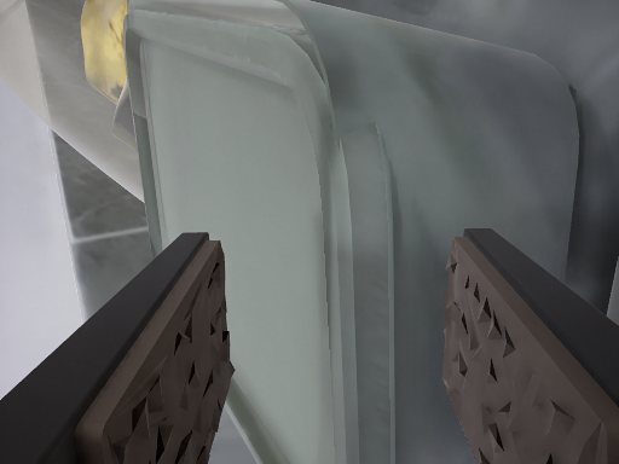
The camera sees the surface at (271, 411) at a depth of 6.6 inches.
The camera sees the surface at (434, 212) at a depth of 4.1 inches.
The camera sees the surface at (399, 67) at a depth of 3.8 inches.
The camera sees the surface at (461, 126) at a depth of 4.1 inches.
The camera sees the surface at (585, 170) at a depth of 5.2 inches.
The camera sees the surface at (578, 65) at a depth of 5.1 inches.
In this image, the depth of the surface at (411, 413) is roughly 4.6 inches.
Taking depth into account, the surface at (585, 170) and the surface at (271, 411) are 4.5 inches apart.
